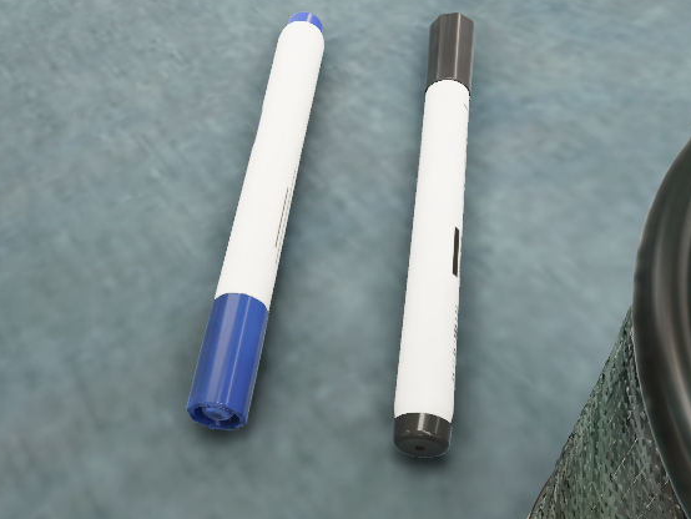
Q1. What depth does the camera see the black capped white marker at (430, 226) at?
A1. 22.9 cm, roughly.

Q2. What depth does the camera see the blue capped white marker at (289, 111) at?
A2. 25.7 cm, roughly.

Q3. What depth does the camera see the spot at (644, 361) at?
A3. 7.5 cm, roughly.

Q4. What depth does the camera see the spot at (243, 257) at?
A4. 22.4 cm, roughly.

